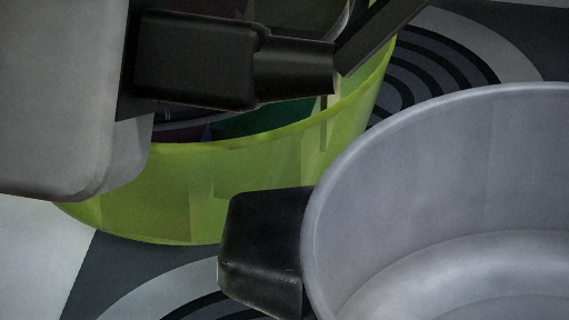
- closer: the spot at pixel (x=397, y=227) or the spot at pixel (x=68, y=156): the spot at pixel (x=68, y=156)
- depth to the spot at pixel (x=459, y=258): 0.440 m
- the spot at pixel (x=79, y=69) depth from viewpoint: 0.186 m
- farther of the spot at pixel (x=273, y=63) and the spot at pixel (x=275, y=273): the spot at pixel (x=275, y=273)
- the spot at pixel (x=220, y=249) camera depth: 0.368 m
